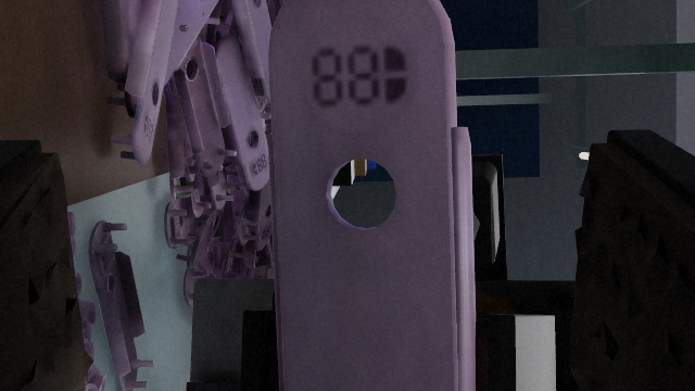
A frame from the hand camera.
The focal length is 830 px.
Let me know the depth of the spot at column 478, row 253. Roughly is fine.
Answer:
21 centimeters.
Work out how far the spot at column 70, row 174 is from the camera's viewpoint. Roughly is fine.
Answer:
33 centimeters.
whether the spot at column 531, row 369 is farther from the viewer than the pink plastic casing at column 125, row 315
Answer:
No.
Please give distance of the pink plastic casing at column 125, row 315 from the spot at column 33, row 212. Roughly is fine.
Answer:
36 centimeters.
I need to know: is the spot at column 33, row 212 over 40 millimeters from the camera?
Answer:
Yes.
